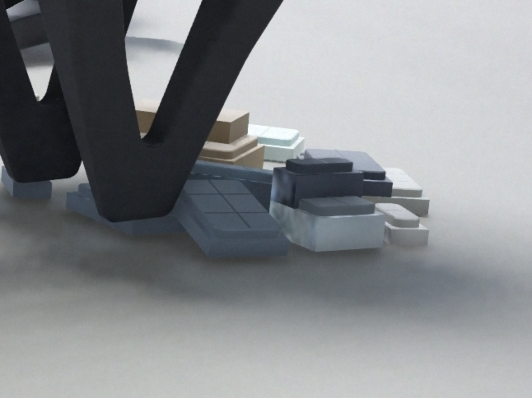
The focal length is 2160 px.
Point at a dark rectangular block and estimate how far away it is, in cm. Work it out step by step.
Location: (312, 172)
Endpoints: (271, 185), (363, 178)
Apparent size = √((363 - 271)² + (185 - 178)²) = 92 px
Actual size ≈ 1.8 cm
Depth = focal length × actual size / apparent size = 2160 × 1.8 / 92 = 42.3 cm
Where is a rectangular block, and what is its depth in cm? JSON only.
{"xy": [342, 228], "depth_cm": 40.3}
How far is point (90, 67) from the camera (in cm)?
37.7
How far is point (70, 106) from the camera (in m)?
0.385
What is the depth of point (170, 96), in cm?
39.6
